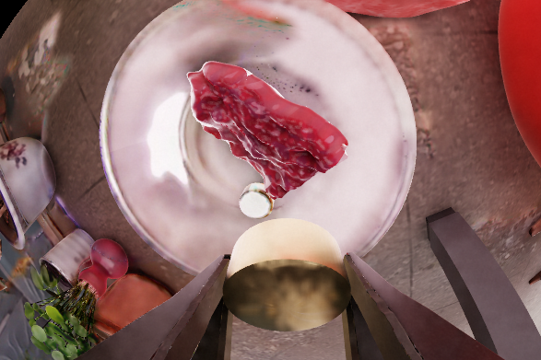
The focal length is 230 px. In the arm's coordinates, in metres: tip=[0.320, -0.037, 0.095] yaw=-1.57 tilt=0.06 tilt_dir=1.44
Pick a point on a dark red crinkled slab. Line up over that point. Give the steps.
Dark red crinkled slab: at (223, 103)
Going straight down, the gripper lands at: (295, 150)
Gap right in the picture ~ -0.075 m
Gap up in the picture ~ 0.047 m
Picture right, in the arm's axes = (cos(yaw), sin(yaw)) = (cos(-1.57), sin(-1.57)) = (0.001, -1.000)
Picture up, in the arm's axes = (-sin(yaw), cos(yaw)) = (1.000, 0.001)
Move = gap right * picture right + gap up * picture up = -0.075 * (0.001, -1.000) + 0.047 * (1.000, 0.001) = (0.047, 0.075) m
Goal = tip + move = (0.320, -0.037) + (0.047, 0.075) = (0.367, 0.038) m
Length of the move = sqrt(0.047**2 + 0.075**2) = 0.089 m
Lined up before the move (within 0.02 m)? 0.089 >= 0.02, so no
